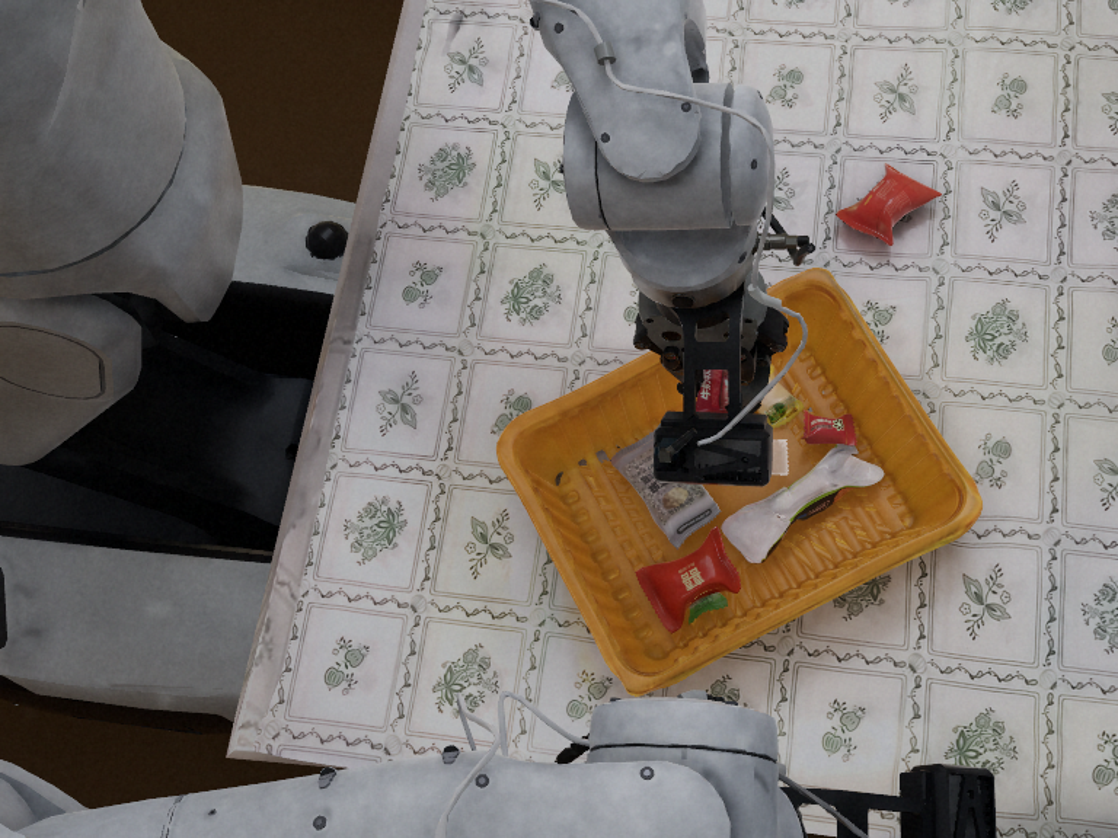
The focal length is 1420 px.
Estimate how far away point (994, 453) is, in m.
1.01
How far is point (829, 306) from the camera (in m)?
1.02
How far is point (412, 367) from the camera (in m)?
1.09
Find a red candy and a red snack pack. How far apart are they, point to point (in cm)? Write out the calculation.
Red candy: pixel (829, 432), depth ≈ 101.1 cm
Red snack pack: pixel (655, 581), depth ≈ 97.6 cm
Difference in the image plane ≈ 16.2 cm
Depth difference = 101.1 − 97.6 = 3.5 cm
Distance = √(difference in the image plane² + depth difference²) = √(16.2² + 3.5²) = 16.6 cm
